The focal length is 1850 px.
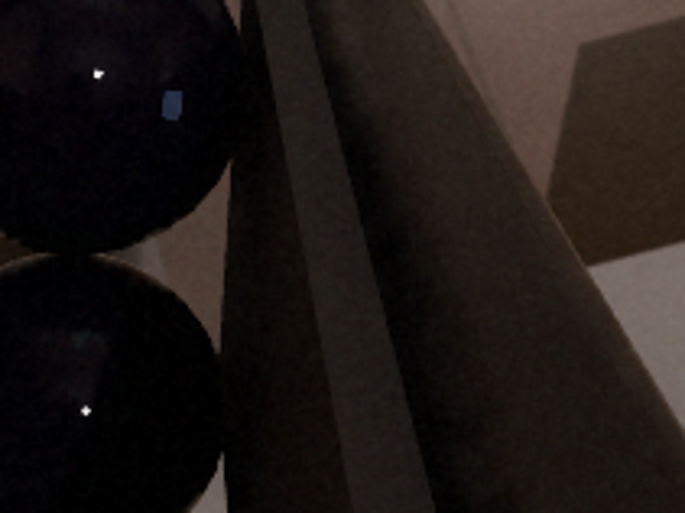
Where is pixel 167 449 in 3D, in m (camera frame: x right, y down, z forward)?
(-0.007, 0.008, 0.077)

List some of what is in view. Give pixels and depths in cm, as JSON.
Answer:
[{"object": "dark purple bead bracelet", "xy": [40, 102], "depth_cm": 7.2}]

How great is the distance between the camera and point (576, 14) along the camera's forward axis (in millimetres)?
138

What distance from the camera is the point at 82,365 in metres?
0.076

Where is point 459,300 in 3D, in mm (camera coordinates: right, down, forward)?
(3, 1, 53)

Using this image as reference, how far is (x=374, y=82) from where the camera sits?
6.8 centimetres

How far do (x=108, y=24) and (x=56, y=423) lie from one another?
0.016 meters

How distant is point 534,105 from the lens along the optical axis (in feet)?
0.455

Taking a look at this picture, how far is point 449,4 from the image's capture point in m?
0.137

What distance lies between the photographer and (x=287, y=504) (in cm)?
6.0

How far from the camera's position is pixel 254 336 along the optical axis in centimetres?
7.4

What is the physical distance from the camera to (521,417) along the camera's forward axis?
47mm

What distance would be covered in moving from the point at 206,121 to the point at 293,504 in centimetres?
2.2

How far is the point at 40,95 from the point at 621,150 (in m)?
0.076
